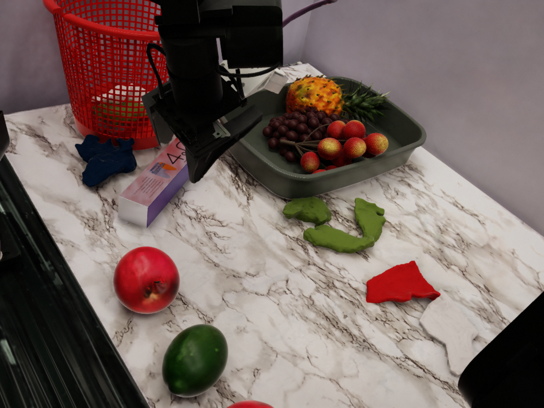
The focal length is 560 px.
What's the range from the camera to point [28, 358]?
Options: 1.31 metres | 0.61 metres | 6.11 metres | 2.83 metres
0.61 metres
Determine whether the long box located at [145, 210] is positioned at a distance of less than 0.3 metres from the camera.
Options: No | Yes
No
Tell me how far into the scene the red basket located at [87, 119] sits, measured from the camera.
Options: 3.70 metres | 2.30 metres | 1.43 metres | 0.89 metres
0.89 metres
Determine whether the red apple located at [141, 278] or the green curved strip located at [371, 233] is closer to the camera.
Options: the green curved strip | the red apple
the red apple
between point [260, 326] and the green oval fruit located at [195, 361] which is further from camera
Options: point [260, 326] | the green oval fruit located at [195, 361]
point [260, 326]
